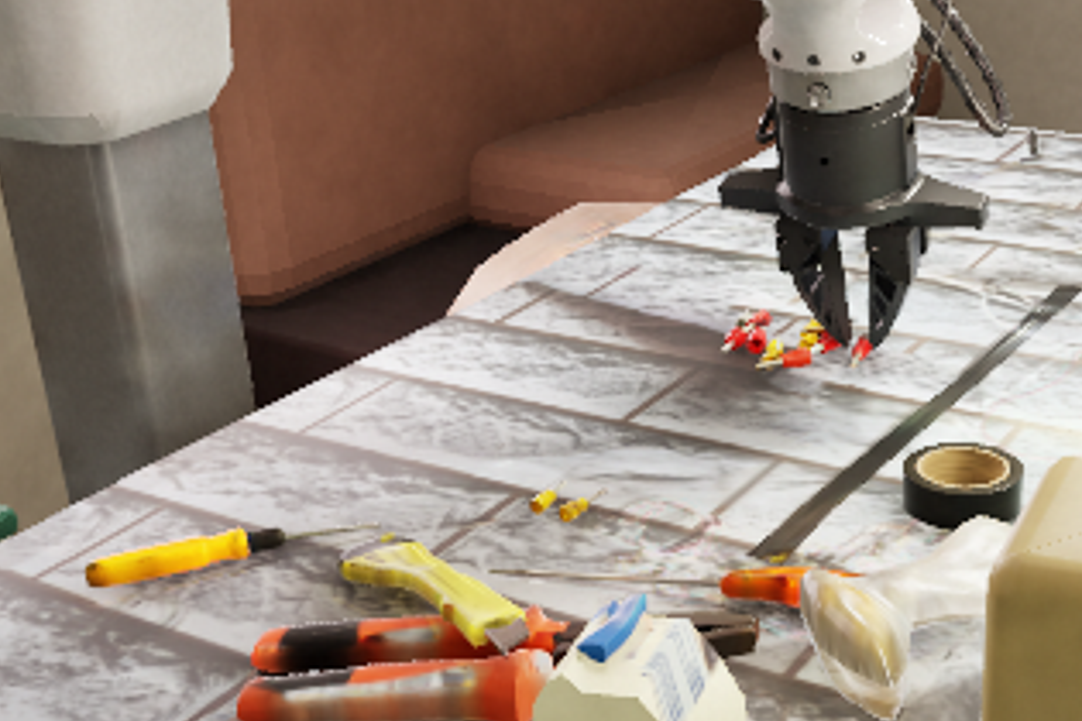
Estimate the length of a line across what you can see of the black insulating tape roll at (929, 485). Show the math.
True size ~ 5.4 cm
Opposite edges: (904, 487), (1022, 487)
Apparent size = 1022 - 904 = 118 px
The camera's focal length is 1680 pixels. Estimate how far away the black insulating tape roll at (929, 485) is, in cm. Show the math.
Depth = focal length * true size / apparent size = 1680 * 5.4 / 118 = 76.9 cm
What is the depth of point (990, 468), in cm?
81.0
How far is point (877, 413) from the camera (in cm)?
90.4
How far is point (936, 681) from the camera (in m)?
0.669
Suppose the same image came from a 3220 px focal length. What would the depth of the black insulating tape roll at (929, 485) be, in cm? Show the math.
Depth = focal length * true size / apparent size = 3220 * 5.4 / 118 = 147.4 cm
